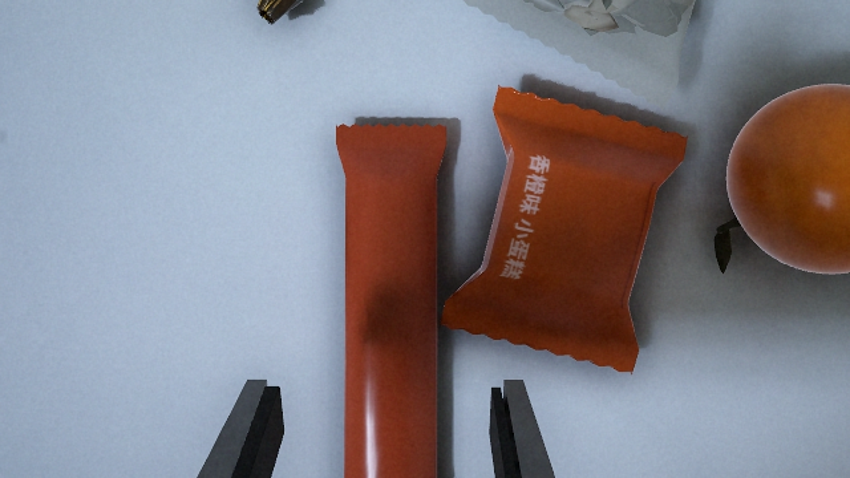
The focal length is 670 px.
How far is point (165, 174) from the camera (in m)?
0.19
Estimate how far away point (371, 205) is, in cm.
17.7
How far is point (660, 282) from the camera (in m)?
0.19
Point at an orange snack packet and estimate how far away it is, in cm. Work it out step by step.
Location: (593, 231)
Endpoints: (536, 350), (595, 110)
Span in the image = √((595 − 536)² + (350 − 110)²) = 247 px
Real span ≈ 6.6 cm
Depth = focal length × real span ÷ span in the image = 670 × 6.6 ÷ 247 = 17.9 cm
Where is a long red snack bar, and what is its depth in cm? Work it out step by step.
Location: (376, 387)
Endpoints: (345, 300), (436, 300)
Span in the image = 436 − 345 = 91 px
Real span ≈ 2.4 cm
Depth = focal length × real span ÷ span in the image = 670 × 2.4 ÷ 91 = 17.7 cm
